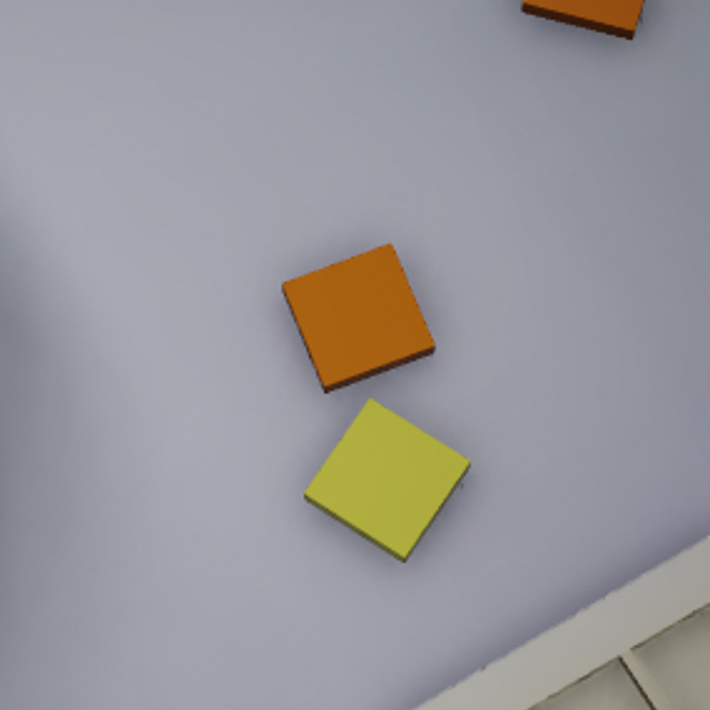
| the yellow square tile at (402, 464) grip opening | 26 mm |
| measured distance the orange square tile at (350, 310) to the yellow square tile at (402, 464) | 37 mm |
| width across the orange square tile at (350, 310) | 27 mm |
